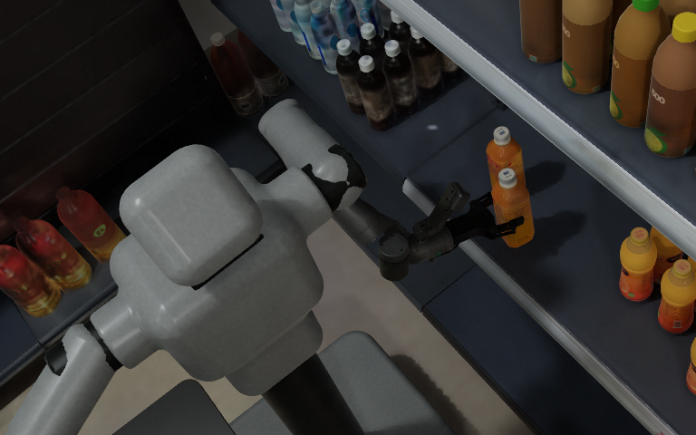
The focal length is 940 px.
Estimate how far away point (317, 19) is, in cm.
219.1
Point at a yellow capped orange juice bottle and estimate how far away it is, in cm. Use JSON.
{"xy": [632, 273], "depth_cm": 173.7}
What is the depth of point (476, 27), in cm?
137.9
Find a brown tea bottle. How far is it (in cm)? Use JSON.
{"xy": [583, 53], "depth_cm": 120.7}
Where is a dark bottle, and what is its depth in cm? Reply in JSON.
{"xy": [376, 105], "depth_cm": 212.4}
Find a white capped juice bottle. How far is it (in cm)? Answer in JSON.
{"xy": [513, 204], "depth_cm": 178.6}
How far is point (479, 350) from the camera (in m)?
2.48
